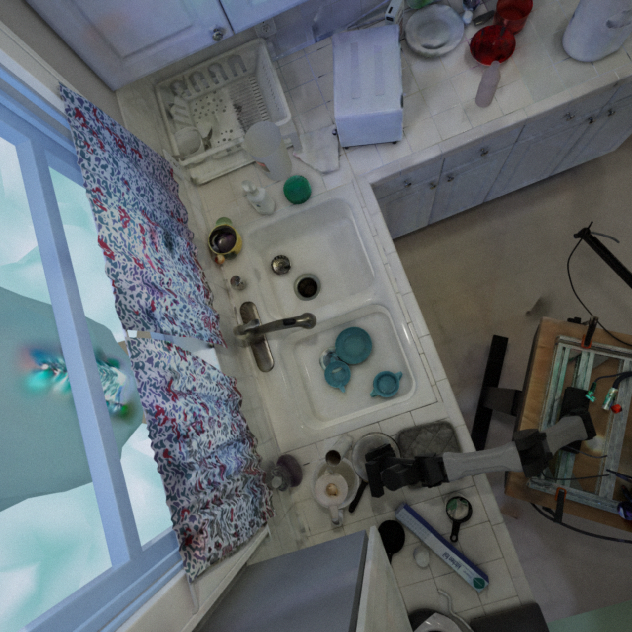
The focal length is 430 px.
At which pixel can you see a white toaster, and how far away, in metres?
[376, 95], 1.387 metres

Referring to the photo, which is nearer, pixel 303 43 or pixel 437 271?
pixel 303 43

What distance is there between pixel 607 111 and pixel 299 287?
141.2 centimetres

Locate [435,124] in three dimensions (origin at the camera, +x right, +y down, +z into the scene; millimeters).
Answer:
(431, -689, 1559)

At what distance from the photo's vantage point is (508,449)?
1055 millimetres

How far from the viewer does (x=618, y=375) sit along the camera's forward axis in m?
1.392

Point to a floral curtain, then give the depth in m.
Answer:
[232, 485], 0.945 m

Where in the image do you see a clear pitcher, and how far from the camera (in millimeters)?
(344, 487), 1304 millimeters

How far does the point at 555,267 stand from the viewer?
2290 mm

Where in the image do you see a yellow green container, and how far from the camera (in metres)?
(228, 242), 1.587 metres

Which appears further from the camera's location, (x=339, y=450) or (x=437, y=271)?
(x=437, y=271)

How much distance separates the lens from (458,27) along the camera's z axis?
5.149ft

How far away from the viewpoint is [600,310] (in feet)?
7.299

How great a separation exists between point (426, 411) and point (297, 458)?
466 mm

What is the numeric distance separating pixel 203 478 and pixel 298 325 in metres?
0.595

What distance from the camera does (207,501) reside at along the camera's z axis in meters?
0.829

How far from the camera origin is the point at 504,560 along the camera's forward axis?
1.334m

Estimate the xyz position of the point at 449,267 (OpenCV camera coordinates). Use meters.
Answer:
(0.733, -0.268, 2.385)

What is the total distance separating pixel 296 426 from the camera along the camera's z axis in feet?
4.893

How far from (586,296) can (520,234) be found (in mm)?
461

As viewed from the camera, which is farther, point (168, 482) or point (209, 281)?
point (209, 281)

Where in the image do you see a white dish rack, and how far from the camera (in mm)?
(187, 142), 1650 mm
